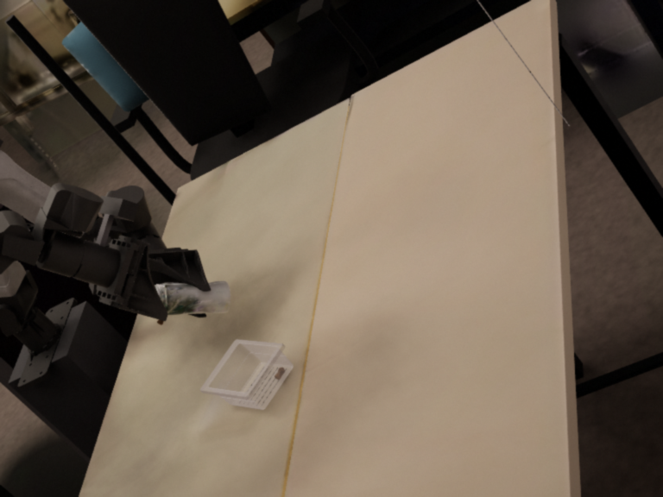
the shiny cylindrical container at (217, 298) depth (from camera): 208 cm
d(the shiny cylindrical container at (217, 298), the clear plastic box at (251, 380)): 15 cm
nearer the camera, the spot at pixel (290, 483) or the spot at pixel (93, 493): the spot at pixel (290, 483)
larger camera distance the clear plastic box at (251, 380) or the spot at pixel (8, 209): the spot at pixel (8, 209)
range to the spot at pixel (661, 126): 323 cm
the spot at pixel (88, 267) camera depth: 192 cm
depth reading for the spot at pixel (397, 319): 190 cm
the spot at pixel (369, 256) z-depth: 206 cm
